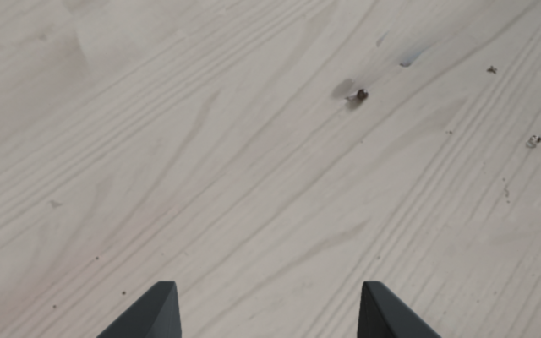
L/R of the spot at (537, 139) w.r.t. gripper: right
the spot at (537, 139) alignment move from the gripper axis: right: 13.5 cm; down: 5.2 cm
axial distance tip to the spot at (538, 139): 17.4 cm
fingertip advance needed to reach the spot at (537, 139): 17.4 cm
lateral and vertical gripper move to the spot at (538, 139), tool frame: right: 13.6 cm; down: 5.2 cm
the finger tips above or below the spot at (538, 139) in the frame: below
